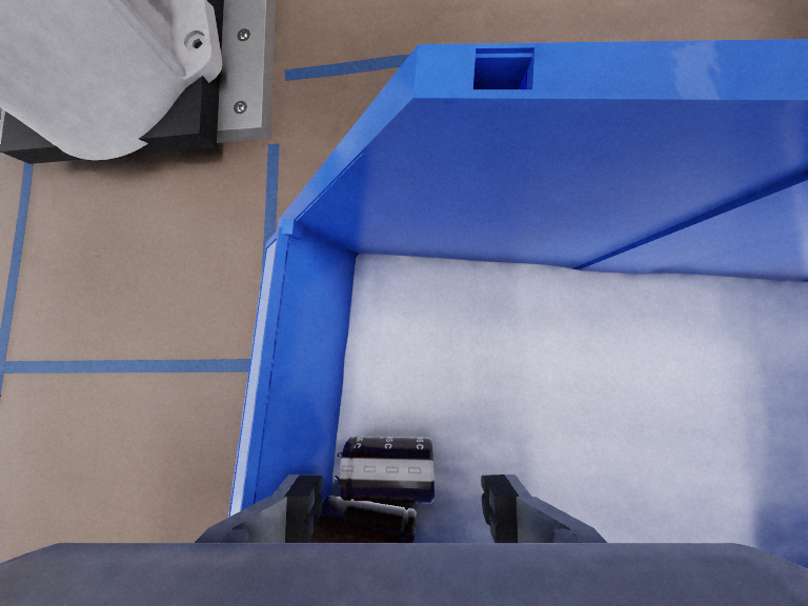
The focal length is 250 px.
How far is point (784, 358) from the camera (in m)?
0.136
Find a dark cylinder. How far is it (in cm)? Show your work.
Position in the image: (410, 475)
Edge pixels: (339, 468), (433, 470)
Span in the image = sqrt((433 - 339)^2 + (470 - 468)^2) = 94 px
Actual span: about 4.6 cm
Distance from the camera = focal length * actual span / span in the image = 250 * 4.6 / 94 = 12.2 cm
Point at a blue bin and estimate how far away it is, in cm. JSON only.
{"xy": [672, 144], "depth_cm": 5.7}
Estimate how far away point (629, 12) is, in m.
0.197
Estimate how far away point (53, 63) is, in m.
0.145
